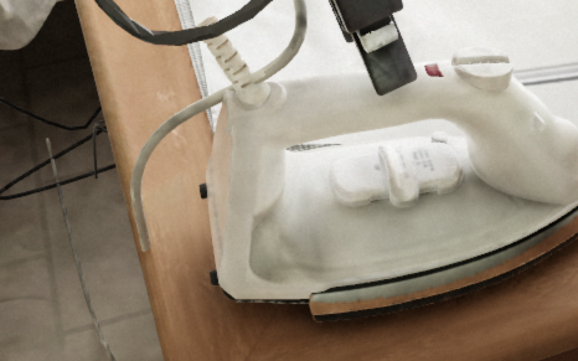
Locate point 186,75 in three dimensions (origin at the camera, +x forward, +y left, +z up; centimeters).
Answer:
(70.1, 7.6, 7.9)

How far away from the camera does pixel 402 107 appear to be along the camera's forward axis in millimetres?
476

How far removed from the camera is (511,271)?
0.540m

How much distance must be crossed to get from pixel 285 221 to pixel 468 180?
0.110m

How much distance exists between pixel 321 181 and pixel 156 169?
148 millimetres

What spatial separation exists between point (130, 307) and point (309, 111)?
3.038ft

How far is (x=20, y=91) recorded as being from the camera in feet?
5.546

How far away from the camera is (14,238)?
1.447 m

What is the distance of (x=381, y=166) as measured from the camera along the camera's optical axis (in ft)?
1.732

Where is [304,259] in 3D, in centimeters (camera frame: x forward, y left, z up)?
(50.5, -0.8, -4.3)

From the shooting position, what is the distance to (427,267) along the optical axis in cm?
51.4

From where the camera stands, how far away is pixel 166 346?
0.542 m

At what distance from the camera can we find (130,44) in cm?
73.1

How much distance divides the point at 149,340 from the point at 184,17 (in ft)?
2.176

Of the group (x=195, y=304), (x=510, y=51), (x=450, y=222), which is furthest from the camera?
(x=510, y=51)

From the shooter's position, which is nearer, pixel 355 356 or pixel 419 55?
pixel 355 356

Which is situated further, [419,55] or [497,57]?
[419,55]
